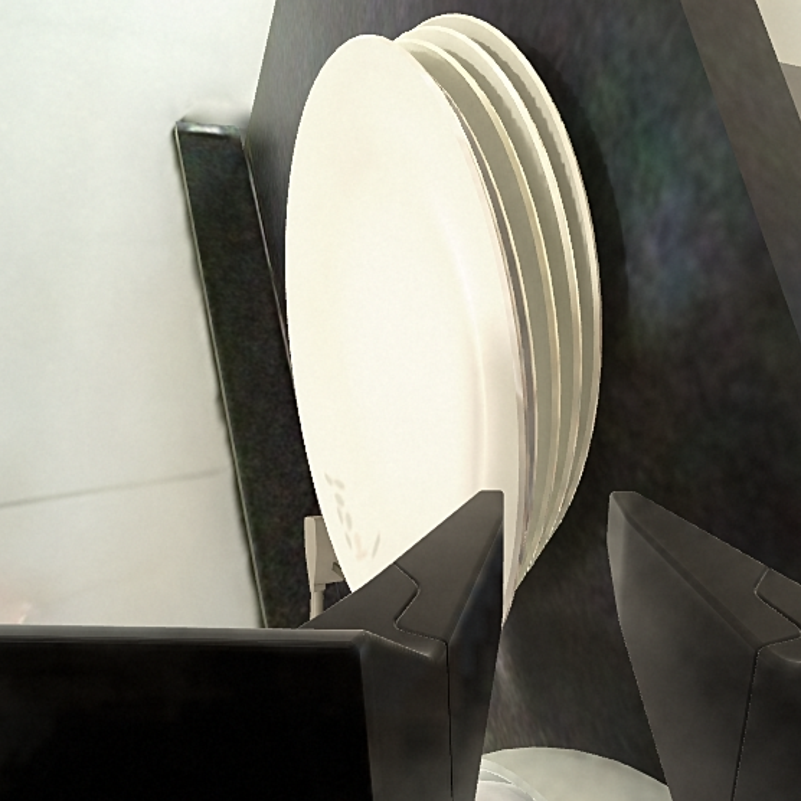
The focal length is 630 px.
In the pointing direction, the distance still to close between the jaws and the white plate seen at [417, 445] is 9.7 centimeters.
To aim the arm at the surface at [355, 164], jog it 6.0 centimeters left and 6.2 centimeters up.
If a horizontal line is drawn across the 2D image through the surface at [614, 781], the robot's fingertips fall above it.
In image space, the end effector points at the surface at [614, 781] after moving down.
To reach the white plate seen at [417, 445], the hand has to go left.
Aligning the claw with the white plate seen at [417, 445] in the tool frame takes 3.8 centimeters left and 2.6 centimeters down.
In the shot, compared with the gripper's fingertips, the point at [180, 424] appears higher.
